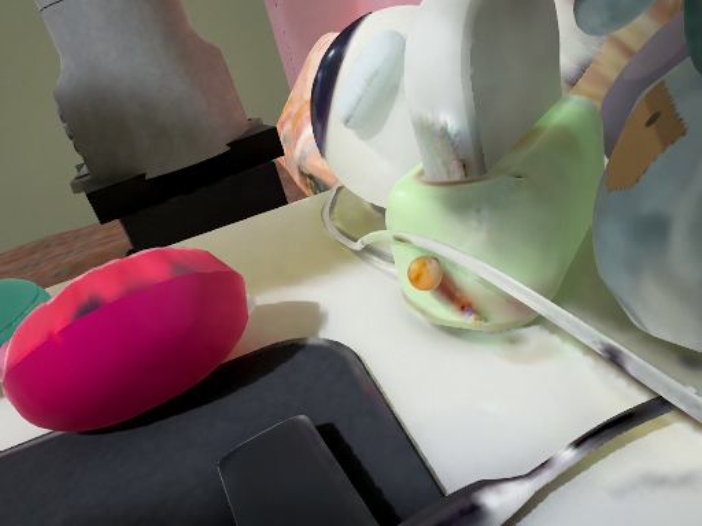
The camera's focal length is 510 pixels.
What is the distance between the camera and the pink-red oval shell seen at (56,367)? I need it in inches. No need to be exact.
Answer:
5 inches
Could you figure out which of the spot at (191,340) and the white cable seen at (571,326) is farther away?
Answer:
the spot at (191,340)
The spot at (214,163) is how far from the camera? I need it in inches. No need to be exact.
Answer:
17 inches
